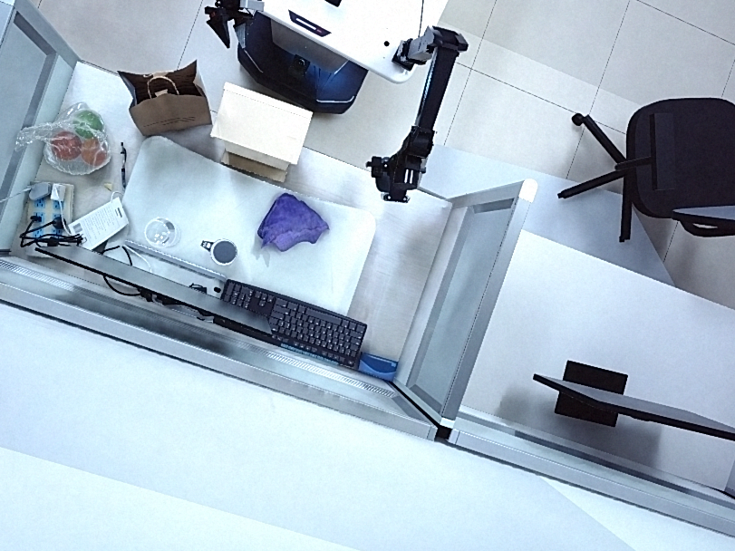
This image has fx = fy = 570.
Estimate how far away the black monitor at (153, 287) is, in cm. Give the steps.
Actual size ≈ 54.3 cm
Opposite edges: (41, 247), (270, 329)
Size in the image = √((270 - 41)² + (329 - 247)²) = 243 px
Distance from the camera = focal length × actual size / size in the image = 570 × 54.3 / 243 = 127.4 cm
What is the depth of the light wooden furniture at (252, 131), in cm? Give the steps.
Actual size ≈ 19.6 cm
Opposite edges: (215, 119), (301, 148)
Size in the image = √((301 - 215)² + (148 - 119)²) = 91 px
Distance from the camera = focal length × actual size / size in the image = 570 × 19.6 / 91 = 122.8 cm
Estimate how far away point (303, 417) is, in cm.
117.3
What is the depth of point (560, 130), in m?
2.63
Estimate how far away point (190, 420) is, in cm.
90.9
